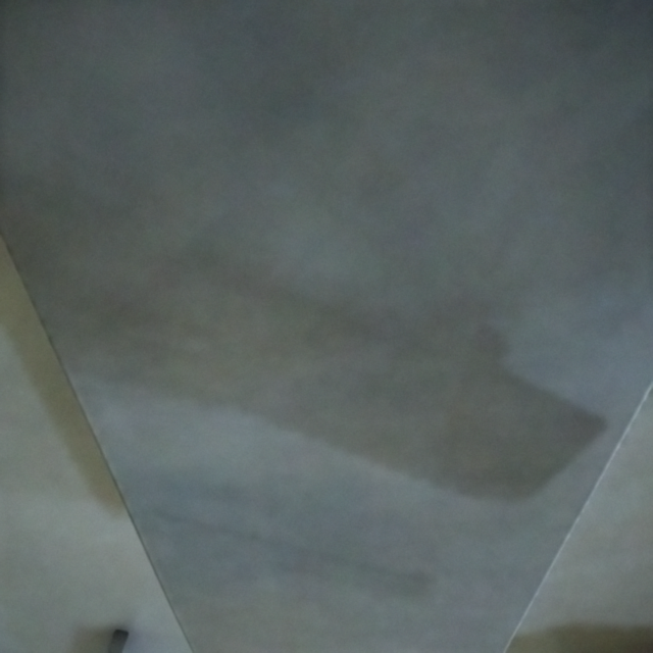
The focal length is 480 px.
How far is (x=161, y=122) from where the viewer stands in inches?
1.68

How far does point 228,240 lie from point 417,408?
33 mm

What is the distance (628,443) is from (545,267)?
126 millimetres

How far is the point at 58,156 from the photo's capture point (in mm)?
45

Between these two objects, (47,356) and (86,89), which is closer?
(86,89)

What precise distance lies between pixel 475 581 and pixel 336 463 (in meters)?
0.044

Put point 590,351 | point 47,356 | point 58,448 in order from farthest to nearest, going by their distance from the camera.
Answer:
1. point 58,448
2. point 47,356
3. point 590,351

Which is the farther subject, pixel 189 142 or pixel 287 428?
pixel 287 428

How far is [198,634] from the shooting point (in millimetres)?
111

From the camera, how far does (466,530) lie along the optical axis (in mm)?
80

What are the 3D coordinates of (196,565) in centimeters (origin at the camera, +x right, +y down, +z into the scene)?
(-2.5, 4.6, 9.1)

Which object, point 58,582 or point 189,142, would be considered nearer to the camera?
point 189,142

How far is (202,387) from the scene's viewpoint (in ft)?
0.203

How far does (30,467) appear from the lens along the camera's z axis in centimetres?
16.0

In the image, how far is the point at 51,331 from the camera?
57 mm

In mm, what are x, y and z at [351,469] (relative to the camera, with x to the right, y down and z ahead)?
(4, 21, 71)

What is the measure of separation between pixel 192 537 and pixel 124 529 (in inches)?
4.64

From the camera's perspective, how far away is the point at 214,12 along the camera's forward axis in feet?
0.123

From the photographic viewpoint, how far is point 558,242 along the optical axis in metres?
0.048

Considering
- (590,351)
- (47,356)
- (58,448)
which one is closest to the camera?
(590,351)

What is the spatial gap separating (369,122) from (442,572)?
82 millimetres

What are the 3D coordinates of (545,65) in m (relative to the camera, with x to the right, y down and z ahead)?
(0.018, -0.021, 0.039)

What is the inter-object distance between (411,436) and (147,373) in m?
0.036
